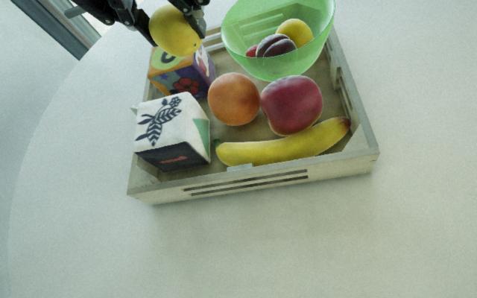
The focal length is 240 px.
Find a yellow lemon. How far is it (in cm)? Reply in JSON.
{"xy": [172, 23], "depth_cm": 24.7}
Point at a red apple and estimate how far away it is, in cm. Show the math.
Position in the image: (301, 105)
Opposite edges: (265, 117), (320, 90)
Size in the image = √((320 - 265)² + (117 - 90)²) = 61 px
Actual size ≈ 7.6 cm
Distance = focal length × actual size / size in the image = 240 × 7.6 / 61 = 29.9 cm
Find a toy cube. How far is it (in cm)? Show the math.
Position in the image: (159, 122)
Opposite edges: (133, 141), (209, 125)
Size in the image = √((209 - 133)² + (141 - 125)²) = 78 px
Actual size ≈ 10.9 cm
Distance = focal length × actual size / size in the image = 240 × 10.9 / 78 = 33.5 cm
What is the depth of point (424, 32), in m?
0.354
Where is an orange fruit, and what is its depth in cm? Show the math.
Position in the image: (225, 97)
Opposite edges: (234, 72), (234, 125)
Size in the image = 125 - 72 = 53 px
Actual size ≈ 7.2 cm
Distance = focal length × actual size / size in the image = 240 × 7.2 / 53 = 32.6 cm
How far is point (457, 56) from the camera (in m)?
0.322
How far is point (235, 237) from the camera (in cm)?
30.3
